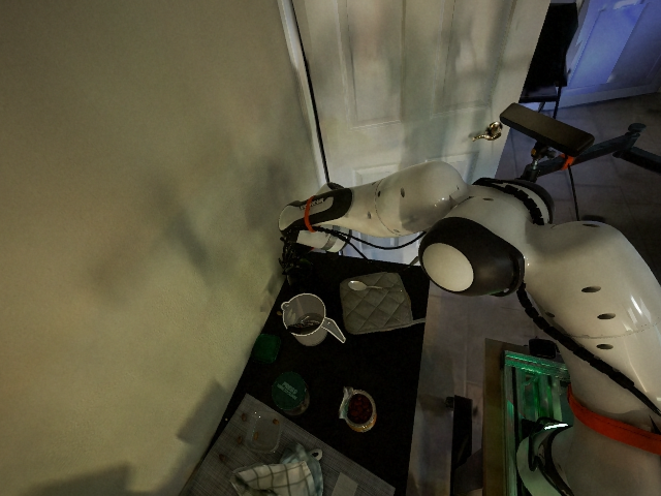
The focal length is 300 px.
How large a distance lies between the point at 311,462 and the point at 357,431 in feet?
0.44

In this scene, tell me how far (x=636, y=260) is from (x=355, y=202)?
1.163 feet

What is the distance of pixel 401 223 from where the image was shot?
18.91 inches

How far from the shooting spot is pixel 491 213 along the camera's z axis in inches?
14.83

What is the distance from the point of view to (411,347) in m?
0.88

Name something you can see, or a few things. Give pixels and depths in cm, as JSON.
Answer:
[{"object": "green lid", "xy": [294, 388], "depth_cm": 73.5}, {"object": "small clear plastic container", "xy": [265, 429], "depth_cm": 78.4}, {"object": "grey pot holder", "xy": [358, 317], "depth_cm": 93.7}, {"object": "translucent jug", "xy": [312, 303], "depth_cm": 92.7}]

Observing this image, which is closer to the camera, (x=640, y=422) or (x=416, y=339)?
(x=640, y=422)

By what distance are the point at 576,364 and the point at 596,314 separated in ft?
0.26

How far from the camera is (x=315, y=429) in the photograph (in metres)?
0.77

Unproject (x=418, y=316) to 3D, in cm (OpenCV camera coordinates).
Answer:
(27.1, 21.2, 93.3)

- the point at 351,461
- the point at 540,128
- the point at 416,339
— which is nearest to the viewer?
the point at 540,128

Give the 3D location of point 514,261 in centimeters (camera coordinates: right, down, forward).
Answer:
(20.5, 1.6, 34.4)

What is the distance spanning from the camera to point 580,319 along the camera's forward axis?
0.34 m

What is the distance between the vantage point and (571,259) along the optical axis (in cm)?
32.9

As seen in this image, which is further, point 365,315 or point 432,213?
point 365,315

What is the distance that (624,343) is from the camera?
12.74 inches

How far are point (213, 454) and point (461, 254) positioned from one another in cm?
81.4

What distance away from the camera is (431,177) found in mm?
428
